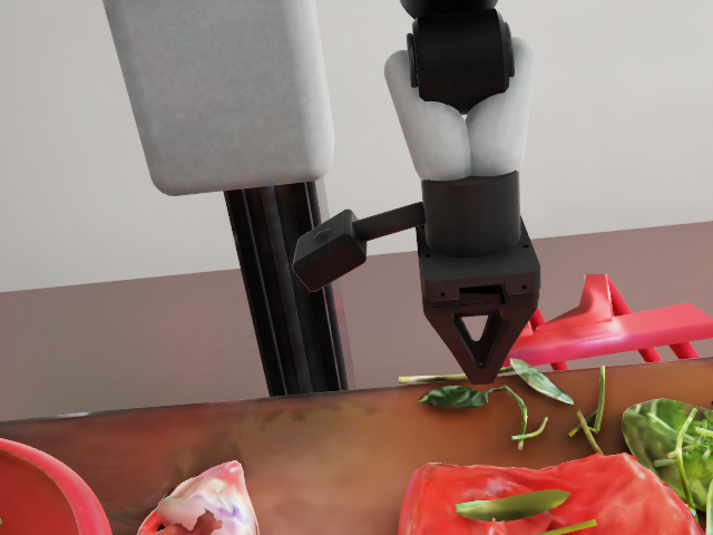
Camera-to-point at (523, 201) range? ~2.22 m
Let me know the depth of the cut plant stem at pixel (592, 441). ~0.53 m
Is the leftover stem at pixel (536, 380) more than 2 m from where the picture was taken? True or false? false
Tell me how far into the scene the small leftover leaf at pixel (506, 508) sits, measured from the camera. ~0.45 m
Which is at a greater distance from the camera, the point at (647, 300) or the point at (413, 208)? the point at (647, 300)
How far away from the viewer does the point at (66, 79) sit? ~2.07 m
